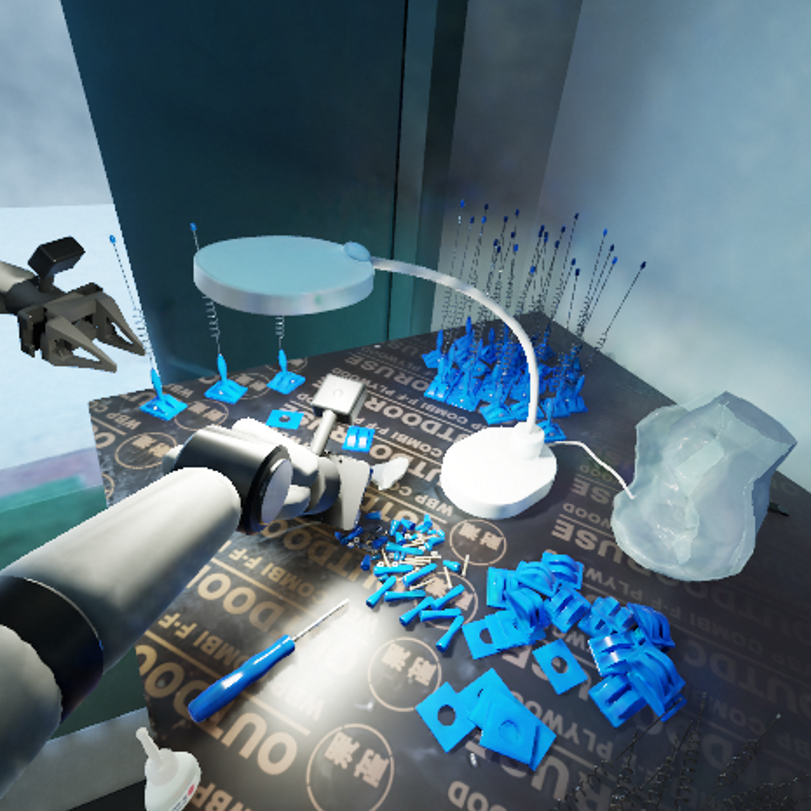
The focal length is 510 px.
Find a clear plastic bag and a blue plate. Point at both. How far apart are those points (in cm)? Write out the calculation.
Clear plastic bag: at (682, 522), depth ≈ 59.9 cm
Blue plate: at (424, 710), depth ≈ 42.1 cm
Offset across the image ≈ 31.3 cm
Depth offset = 59.9 - 42.1 = 17.8 cm
Straight-line distance = sqrt(offset across the image^2 + depth offset^2) = sqrt(31.3^2 + 17.8^2) = 36.0 cm
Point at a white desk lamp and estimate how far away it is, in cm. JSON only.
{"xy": [306, 281], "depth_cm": 36.5}
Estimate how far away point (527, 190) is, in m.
1.00
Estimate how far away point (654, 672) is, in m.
0.44
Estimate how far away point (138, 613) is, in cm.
22.6
